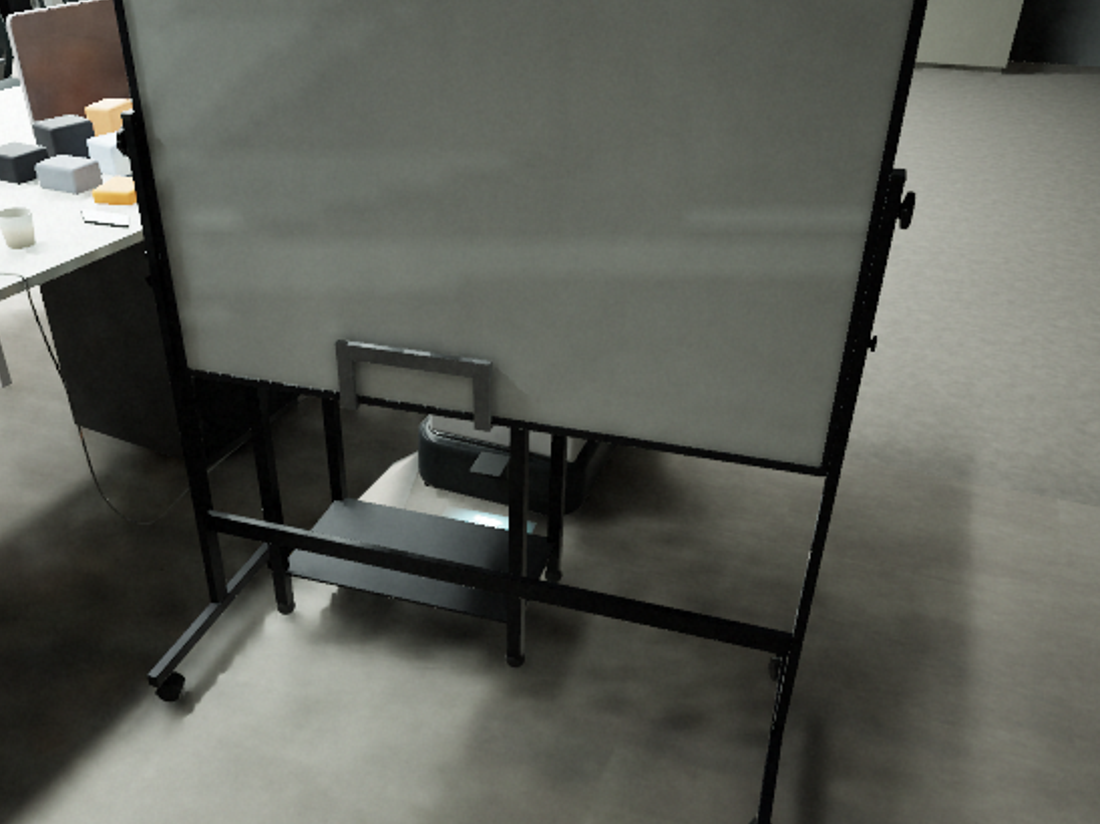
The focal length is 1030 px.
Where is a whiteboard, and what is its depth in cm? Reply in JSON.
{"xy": [694, 183], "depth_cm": 150.6}
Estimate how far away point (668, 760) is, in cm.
204.8
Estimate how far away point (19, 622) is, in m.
2.392
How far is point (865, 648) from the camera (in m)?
2.319
